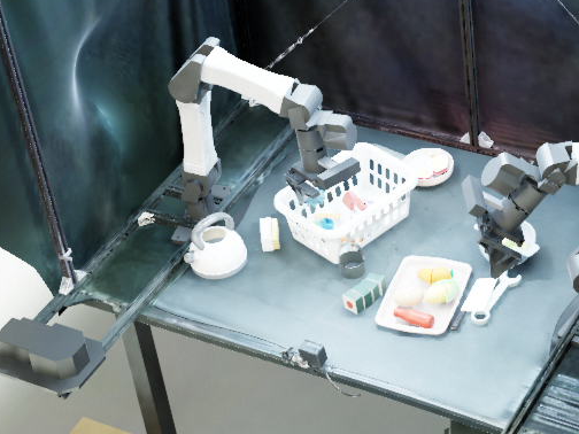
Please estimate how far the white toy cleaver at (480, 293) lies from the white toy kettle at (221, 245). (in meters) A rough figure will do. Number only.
0.6
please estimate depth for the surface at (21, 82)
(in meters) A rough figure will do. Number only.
3.2
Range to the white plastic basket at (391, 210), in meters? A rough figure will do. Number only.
3.5
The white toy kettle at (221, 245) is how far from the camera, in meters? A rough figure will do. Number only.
3.5
